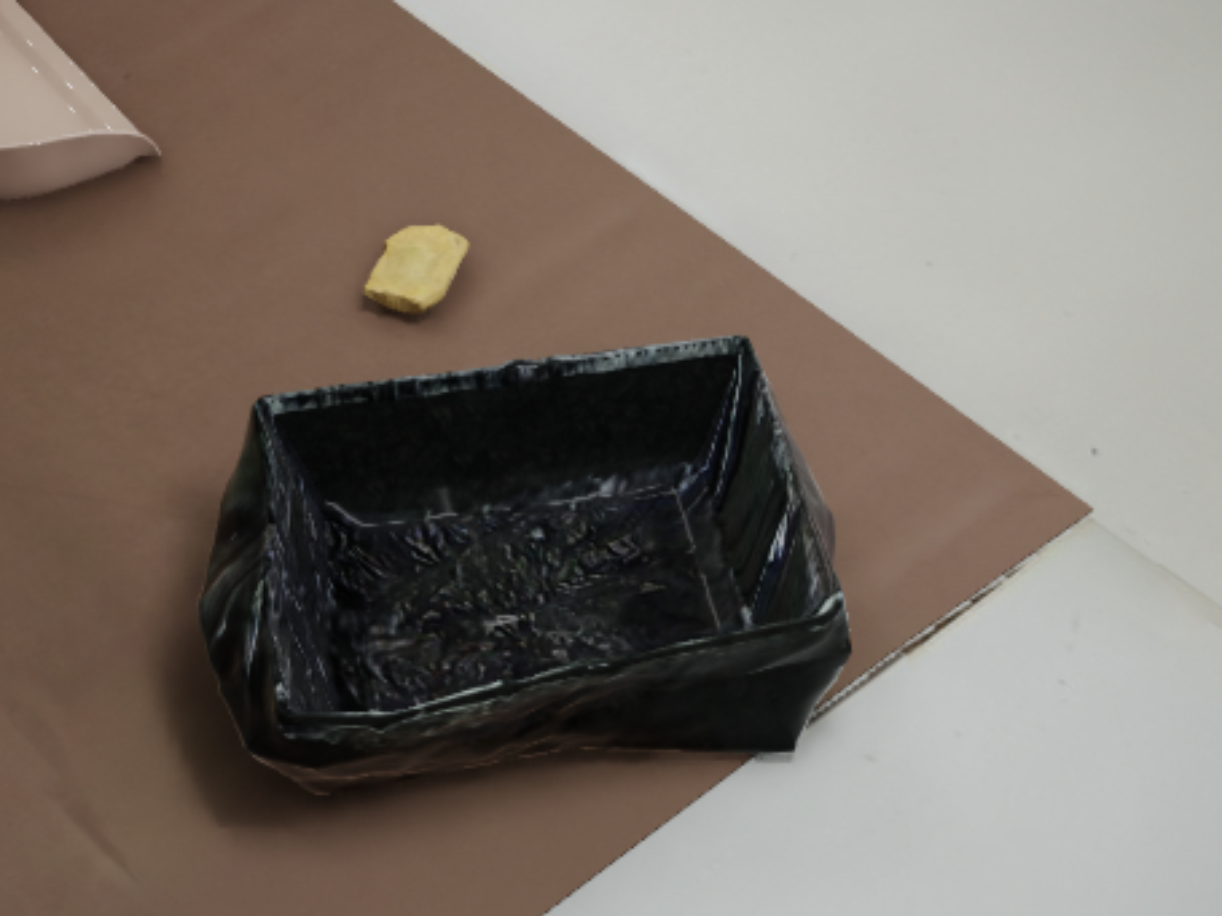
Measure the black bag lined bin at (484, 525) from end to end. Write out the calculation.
True size ~ 38.1 cm
Opposite edges: (196, 609), (835, 535)
Size in pixels = sqrt((835 - 196)**2 + (609 - 535)**2) = 643 px
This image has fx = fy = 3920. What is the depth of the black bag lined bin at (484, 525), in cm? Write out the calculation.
Distance from the camera = focal length * true size / size in pixels = 3920 * 38.1 / 643 = 232.3 cm
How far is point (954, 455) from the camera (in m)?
2.505
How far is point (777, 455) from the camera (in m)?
2.372
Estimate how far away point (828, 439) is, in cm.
251.6
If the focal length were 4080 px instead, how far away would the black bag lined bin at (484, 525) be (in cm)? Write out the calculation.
Distance from the camera = focal length * true size / size in pixels = 4080 * 38.1 / 643 = 241.8 cm
